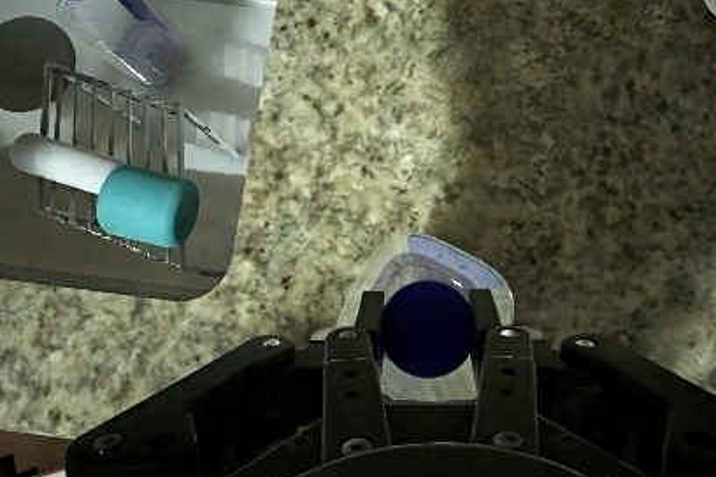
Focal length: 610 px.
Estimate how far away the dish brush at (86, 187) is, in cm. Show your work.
True span ~ 13.9 cm
Edges: (14, 165), (196, 220)
Span in pixels = sqrt((196 - 14)**2 + (220 - 165)**2) = 190 px
Distance = focal length * true span / span in pixels = 610 * 13.9 / 190 = 44.6 cm
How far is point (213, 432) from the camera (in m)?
0.14
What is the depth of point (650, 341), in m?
0.43
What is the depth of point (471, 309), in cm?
19.1
